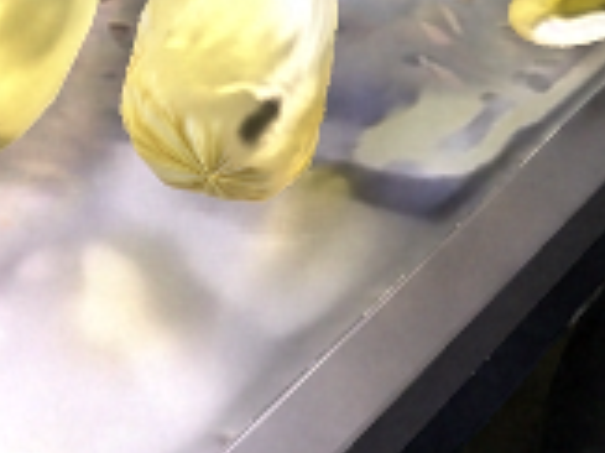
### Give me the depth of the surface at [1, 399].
27.5 cm

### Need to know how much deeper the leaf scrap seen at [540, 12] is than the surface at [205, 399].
9.7 cm

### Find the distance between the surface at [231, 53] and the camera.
29.0 cm

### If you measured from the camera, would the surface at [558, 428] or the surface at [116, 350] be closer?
the surface at [116, 350]

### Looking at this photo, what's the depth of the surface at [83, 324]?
29.1 cm

